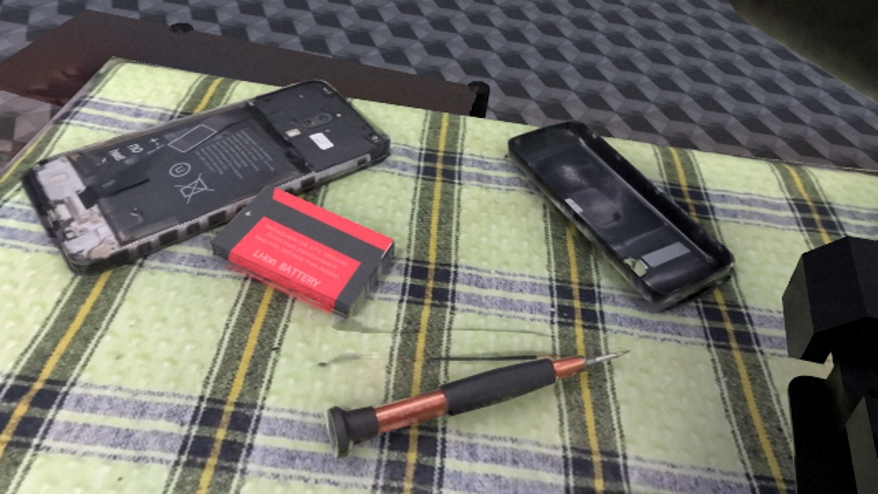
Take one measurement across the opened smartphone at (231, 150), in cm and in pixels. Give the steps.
True size: about 16.4 cm
Endpoints: (52, 222), (351, 102)
Size in the image = sqrt((351 - 52)^2 + (222 - 102)^2) = 322 px
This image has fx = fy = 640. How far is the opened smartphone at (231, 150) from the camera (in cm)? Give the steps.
Distance from the camera = focal length * true size / size in the image = 640 * 16.4 / 322 = 32.6 cm
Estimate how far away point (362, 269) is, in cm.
28.4
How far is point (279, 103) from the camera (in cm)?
36.3
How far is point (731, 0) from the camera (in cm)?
14.2
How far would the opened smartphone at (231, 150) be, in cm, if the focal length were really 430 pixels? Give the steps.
Distance from the camera = focal length * true size / size in the image = 430 * 16.4 / 322 = 21.9 cm
